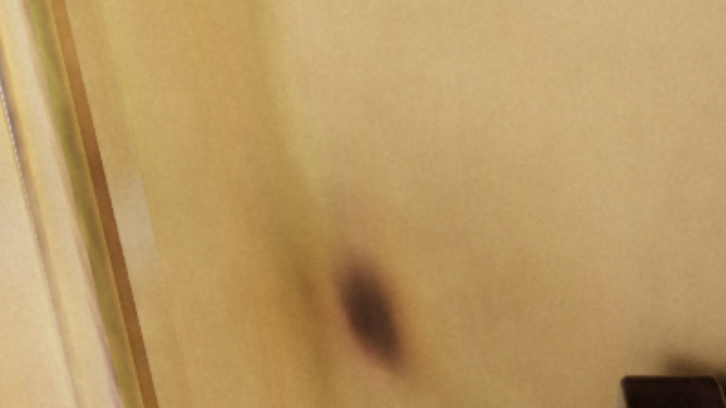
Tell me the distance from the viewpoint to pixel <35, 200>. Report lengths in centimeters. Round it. About 26 cm
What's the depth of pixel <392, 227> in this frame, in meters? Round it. About 0.13 m
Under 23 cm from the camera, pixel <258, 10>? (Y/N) Y
